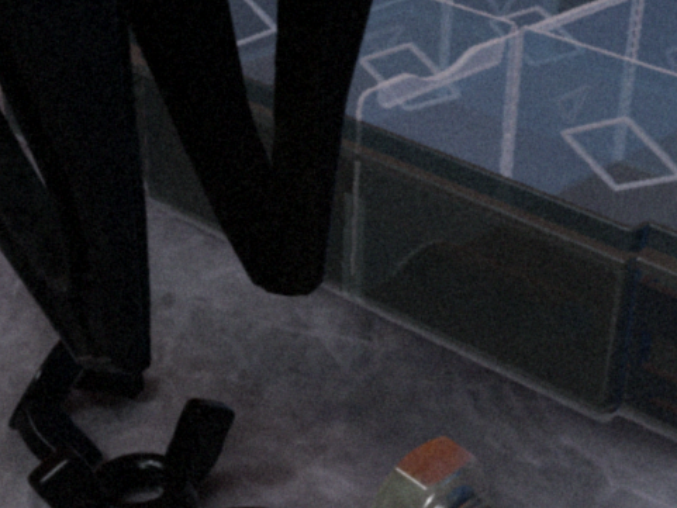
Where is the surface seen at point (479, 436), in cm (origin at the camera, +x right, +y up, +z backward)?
(3.1, -4.0, -28.4)

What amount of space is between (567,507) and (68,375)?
0.10 m

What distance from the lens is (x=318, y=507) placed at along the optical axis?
262 mm

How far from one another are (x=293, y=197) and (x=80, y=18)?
2.23 inches

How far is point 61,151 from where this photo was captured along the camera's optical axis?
0.18 metres

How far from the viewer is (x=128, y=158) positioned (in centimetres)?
18.4

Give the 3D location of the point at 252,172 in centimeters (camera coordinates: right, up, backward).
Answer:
(-1.5, 1.4, -23.0)

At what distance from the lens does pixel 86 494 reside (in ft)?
0.81

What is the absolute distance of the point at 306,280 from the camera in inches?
8.76

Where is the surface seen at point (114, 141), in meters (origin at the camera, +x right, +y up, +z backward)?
(-0.030, 0.015, -0.182)

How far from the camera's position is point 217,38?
236 millimetres

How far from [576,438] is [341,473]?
53 mm

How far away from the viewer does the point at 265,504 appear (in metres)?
0.26

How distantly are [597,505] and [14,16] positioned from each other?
0.16m

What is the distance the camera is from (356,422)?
0.29m

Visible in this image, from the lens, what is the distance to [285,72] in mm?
210
